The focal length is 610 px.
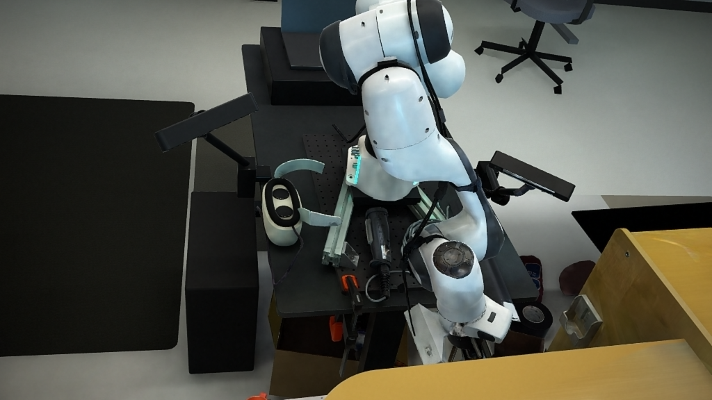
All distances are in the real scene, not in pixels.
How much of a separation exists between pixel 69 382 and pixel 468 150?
207.7cm

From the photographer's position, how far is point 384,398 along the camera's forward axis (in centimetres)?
81.0

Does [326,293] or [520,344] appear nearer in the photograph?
[326,293]

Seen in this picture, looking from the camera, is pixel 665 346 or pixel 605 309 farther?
pixel 605 309

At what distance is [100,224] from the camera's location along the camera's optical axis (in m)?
2.345

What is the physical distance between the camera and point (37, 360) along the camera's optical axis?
187.3cm

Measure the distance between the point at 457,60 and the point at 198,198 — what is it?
1024 mm

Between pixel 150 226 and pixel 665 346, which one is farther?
pixel 150 226

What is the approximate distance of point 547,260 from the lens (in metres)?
2.562

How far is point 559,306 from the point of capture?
7.760 ft

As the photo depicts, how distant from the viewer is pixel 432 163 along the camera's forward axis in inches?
38.82

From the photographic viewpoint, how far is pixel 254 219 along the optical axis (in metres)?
1.908

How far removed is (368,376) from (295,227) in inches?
22.75

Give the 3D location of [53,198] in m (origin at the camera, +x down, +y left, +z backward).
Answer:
(-0.004, 1.187, -2.415)

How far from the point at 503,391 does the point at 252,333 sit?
1112mm

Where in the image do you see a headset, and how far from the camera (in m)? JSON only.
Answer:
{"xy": [282, 217], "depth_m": 1.378}

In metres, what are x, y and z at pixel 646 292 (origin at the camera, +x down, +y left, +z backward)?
(0.157, -0.496, -1.048)

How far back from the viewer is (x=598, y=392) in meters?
0.868
